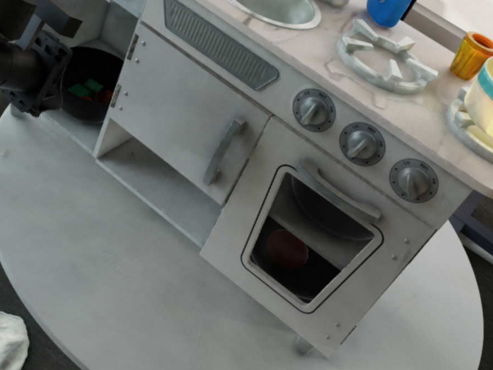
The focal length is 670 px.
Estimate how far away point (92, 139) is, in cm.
116.9
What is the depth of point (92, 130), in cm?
118.7
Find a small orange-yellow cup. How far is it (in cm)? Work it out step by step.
Location: (476, 52)
Opposite edges: (457, 76), (486, 37)
Size in the image = √((486 − 457)² + (76 − 37)²) = 49 px
Real size ≈ 6.9 cm
Distance = focal length × real size / size in the image = 670 × 6.9 / 49 = 94.3 cm
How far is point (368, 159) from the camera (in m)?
0.842
